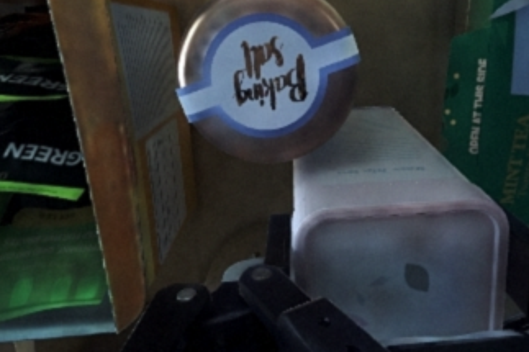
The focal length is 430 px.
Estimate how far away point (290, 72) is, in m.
0.147
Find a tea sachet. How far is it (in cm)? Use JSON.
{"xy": [48, 82], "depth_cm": 17.2}
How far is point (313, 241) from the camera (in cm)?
13.0
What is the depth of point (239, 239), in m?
0.293
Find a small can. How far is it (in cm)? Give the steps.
Position in the image: (269, 74)
Edge pixels: (256, 137), (278, 14)
Size in pixels = √((278 - 256)² + (137 - 14)²) = 125 px
Actual size ≈ 4.2 cm
Depth = focal length × actual size / size in pixels = 430 × 4.2 / 125 = 14.4 cm
